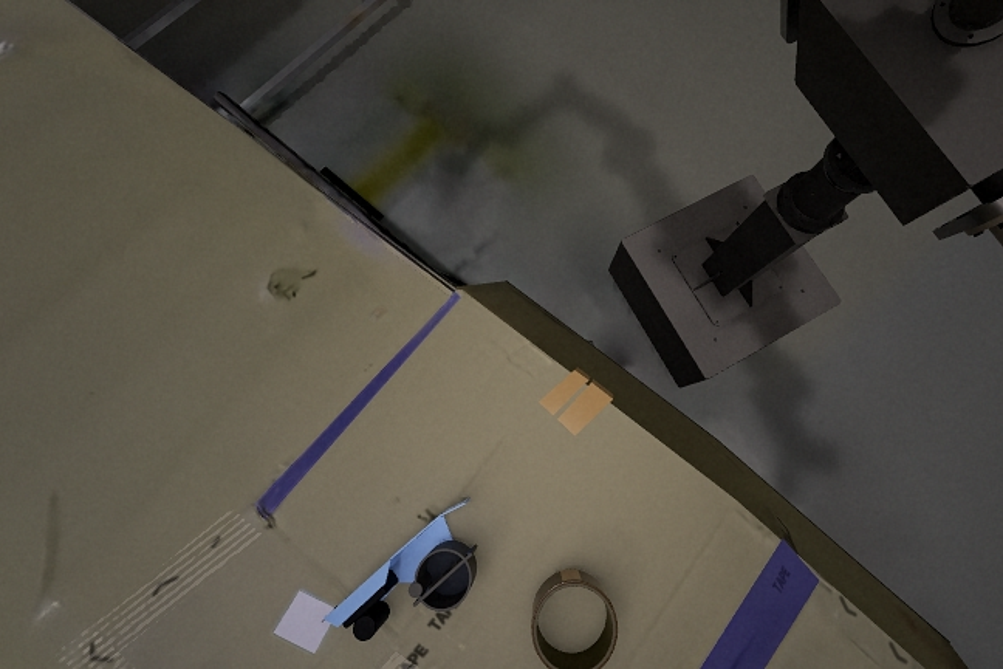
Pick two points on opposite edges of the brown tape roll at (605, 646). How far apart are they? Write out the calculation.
Physical size ≈ 9.9 cm
Edges: (530, 619), (617, 619)
Size in pixels = 617 - 530 = 87 px
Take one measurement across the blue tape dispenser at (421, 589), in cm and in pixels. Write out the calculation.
Physical size ≈ 8.4 cm
Edges: (392, 555), (440, 611)
Size in pixels = √((440 - 392)² + (611 - 555)²) = 74 px
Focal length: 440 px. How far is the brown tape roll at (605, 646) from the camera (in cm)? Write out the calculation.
Depth = focal length × physical size / size in pixels = 440 × 9.9 / 87 = 50.1 cm
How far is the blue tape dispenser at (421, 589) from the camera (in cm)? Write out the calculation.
Depth = focal length × physical size / size in pixels = 440 × 8.4 / 74 = 49.9 cm
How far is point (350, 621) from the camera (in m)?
0.492
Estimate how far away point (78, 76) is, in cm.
71.1
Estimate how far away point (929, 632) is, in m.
0.691
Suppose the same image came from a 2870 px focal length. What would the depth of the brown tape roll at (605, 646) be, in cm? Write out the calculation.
Depth = focal length × physical size / size in pixels = 2870 × 9.9 / 87 = 326.6 cm
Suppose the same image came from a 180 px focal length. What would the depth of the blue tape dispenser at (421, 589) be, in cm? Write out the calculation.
Depth = focal length × physical size / size in pixels = 180 × 8.4 / 74 = 20.4 cm
